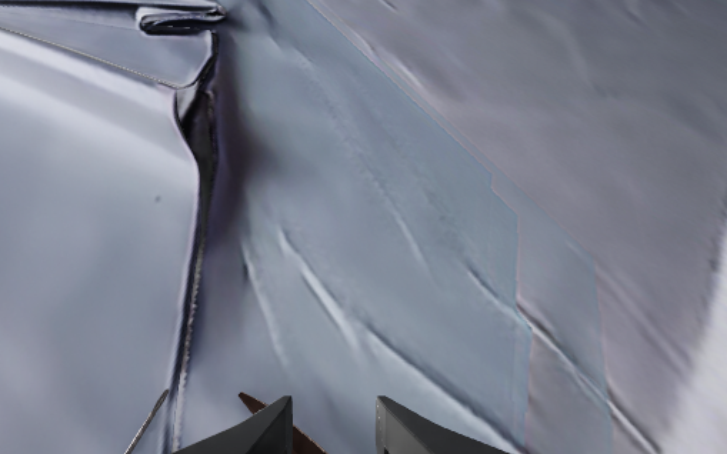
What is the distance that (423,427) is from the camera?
66 millimetres

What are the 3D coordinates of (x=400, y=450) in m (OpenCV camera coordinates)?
(0.007, 0.047, 0.069)

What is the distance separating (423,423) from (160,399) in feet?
0.579

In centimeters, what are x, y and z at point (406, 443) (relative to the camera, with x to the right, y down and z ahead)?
(0.8, 4.3, 6.6)

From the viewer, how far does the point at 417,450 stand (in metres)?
0.059

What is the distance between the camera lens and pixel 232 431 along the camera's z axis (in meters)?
0.060

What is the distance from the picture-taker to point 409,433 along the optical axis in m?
0.064

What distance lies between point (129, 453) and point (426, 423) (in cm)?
18.2

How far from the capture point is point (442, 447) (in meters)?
0.055

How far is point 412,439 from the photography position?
62 mm

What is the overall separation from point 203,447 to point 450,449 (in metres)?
0.039

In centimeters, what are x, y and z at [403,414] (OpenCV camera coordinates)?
(0.8, 4.3, 7.6)

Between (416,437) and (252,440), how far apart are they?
0.028 metres

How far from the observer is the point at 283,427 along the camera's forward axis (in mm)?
77

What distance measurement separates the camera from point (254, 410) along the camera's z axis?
181 millimetres

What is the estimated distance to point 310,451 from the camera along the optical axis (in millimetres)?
174
